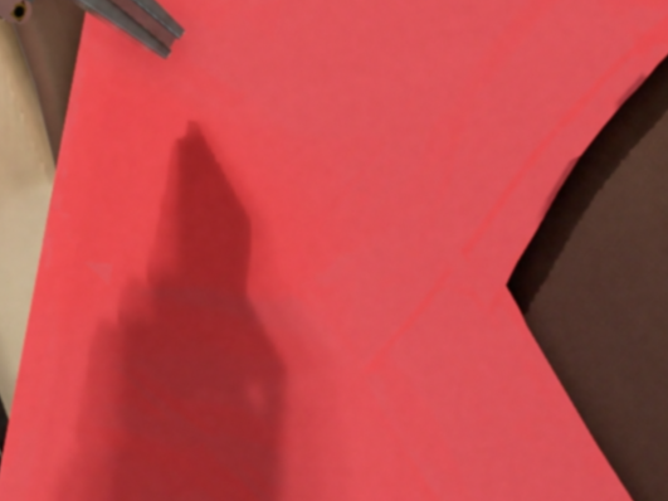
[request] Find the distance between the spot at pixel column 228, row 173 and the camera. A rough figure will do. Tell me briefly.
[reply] The camera is separated from the spot at pixel column 228, row 173 by 30 inches.
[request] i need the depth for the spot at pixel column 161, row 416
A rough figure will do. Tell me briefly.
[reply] Measured from the camera, the spot at pixel column 161, row 416 is 30 inches away.
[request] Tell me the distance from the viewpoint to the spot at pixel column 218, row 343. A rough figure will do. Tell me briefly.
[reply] The camera sees the spot at pixel column 218, row 343 at a depth of 30 inches.
